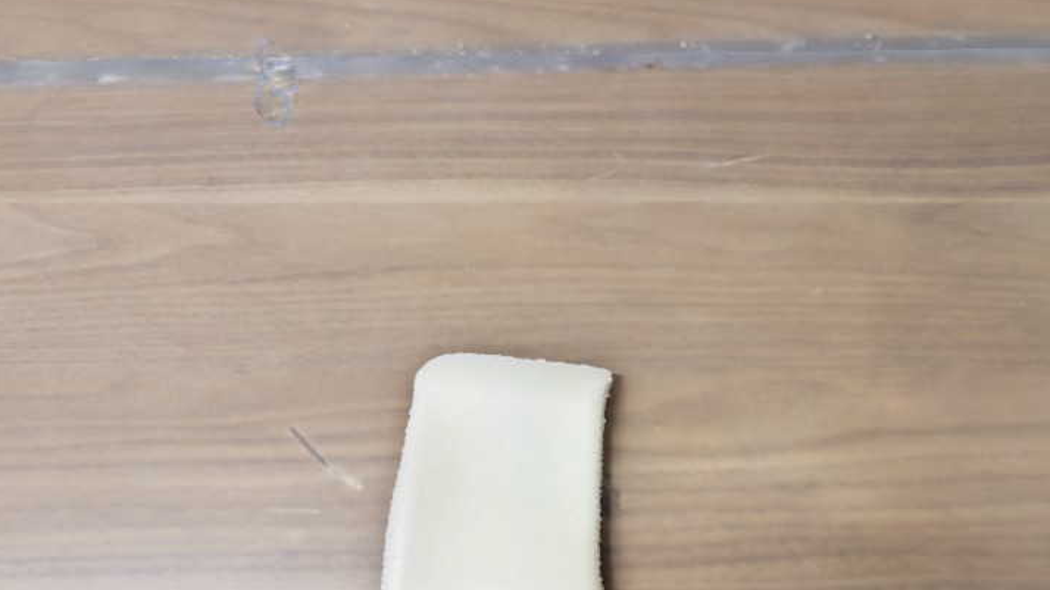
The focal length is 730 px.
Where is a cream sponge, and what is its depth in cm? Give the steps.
Location: (488, 495)
Edge pixels: (389, 511), (599, 528)
Apparent size = √((599 - 389)² + (528 - 511)²) = 211 px
Real size ≈ 7.2 cm
Depth = focal length · real size / apparent size = 730 · 7.2 / 211 = 24.9 cm
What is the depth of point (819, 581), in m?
0.26
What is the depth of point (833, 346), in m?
0.30
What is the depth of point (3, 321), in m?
0.31
